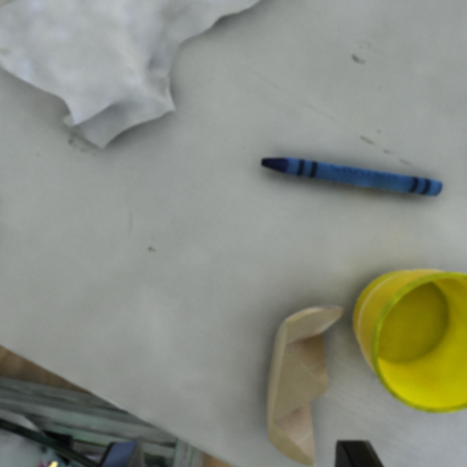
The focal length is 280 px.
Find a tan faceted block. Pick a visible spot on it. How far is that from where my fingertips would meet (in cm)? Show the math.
Where the fingertips would meet: at (240, 463), depth ≈ 7.4 cm
Tan faceted block: at (291, 400), depth ≈ 12.4 cm
Ahead = object depth − fingertip depth = 12.4 − 7.4 = 5.0 cm
Right of the fingertips ≈ 2.4 cm
Down from the fingertips ≈ 1.1 cm
Straight-line distance = √(ahead² + right² + down²) = √(5.0² + 2.4² + 1.1²) = 5.7 cm
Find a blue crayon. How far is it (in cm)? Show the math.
Position in the image: (324, 170)
Opposite edges: (261, 161), (441, 189)
Size in the image = √((441 − 261)² + (189 − 161)²) = 182 px
Actual size ≈ 8.5 cm
Depth = focal length × actual size ÷ size in the image = 280 × 8.5 ÷ 182 = 13.1 cm
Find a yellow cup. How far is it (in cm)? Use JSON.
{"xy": [410, 342], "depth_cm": 14.3}
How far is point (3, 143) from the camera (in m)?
0.136
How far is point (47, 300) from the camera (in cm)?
14.4
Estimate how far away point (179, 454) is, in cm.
35.8
